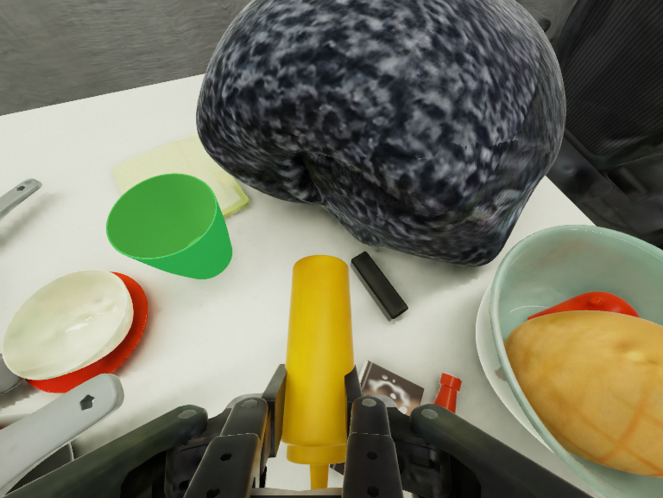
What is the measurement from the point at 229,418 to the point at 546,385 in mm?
175

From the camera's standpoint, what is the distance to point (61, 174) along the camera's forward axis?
298 millimetres

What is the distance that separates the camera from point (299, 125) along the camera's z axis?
0.126 meters

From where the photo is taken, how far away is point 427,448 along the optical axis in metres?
0.074

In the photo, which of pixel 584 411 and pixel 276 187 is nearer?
pixel 584 411

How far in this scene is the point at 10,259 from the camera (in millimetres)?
250

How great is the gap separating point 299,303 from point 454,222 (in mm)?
98

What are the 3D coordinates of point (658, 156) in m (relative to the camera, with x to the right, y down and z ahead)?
(0.690, -0.196, 0.528)

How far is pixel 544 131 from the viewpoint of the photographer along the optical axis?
164mm

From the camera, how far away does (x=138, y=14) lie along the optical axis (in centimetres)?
47.7

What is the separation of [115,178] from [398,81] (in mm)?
332

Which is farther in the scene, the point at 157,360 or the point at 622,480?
the point at 157,360

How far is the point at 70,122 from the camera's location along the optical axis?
1.100ft

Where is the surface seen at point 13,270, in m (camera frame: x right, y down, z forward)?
(-0.313, 0.021, 0.246)

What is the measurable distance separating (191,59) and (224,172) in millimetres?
469

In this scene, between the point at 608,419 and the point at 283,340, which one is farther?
the point at 283,340

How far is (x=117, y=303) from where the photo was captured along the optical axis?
22.5 cm

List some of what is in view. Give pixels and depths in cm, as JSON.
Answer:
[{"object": "yellow squeeze bottle", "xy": [309, 391], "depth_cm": 10.7}, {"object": "small white dish", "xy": [72, 335], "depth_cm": 21.1}, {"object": "green cup", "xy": [177, 234], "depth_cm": 24.6}]
